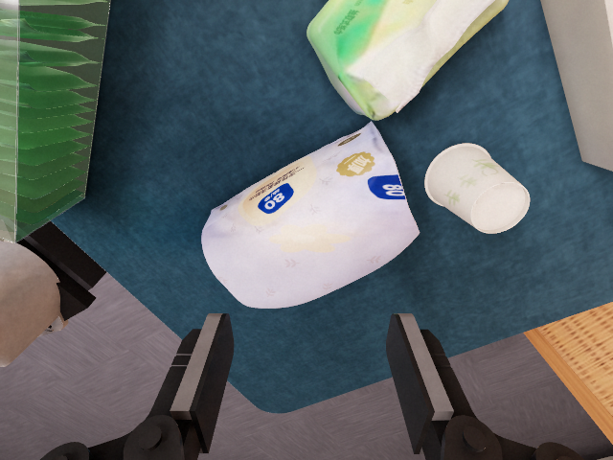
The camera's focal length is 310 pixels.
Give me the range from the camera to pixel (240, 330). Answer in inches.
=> 18.2
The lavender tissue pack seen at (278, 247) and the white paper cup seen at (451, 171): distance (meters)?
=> 0.190
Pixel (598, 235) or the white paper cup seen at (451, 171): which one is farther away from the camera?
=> pixel (598, 235)
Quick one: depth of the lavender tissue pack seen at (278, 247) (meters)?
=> 0.267
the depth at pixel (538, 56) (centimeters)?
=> 28.9
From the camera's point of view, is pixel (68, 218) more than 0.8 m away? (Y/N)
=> N
